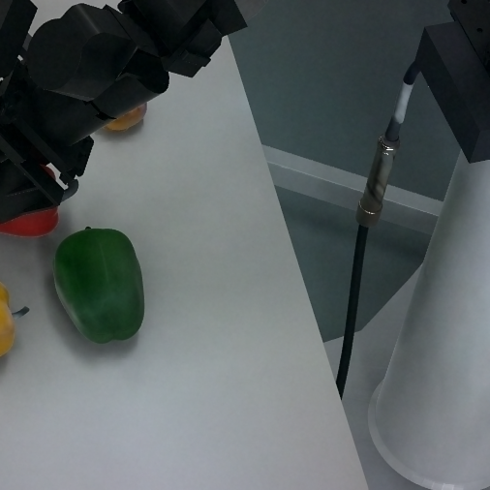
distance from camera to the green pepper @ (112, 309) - 1.8 m
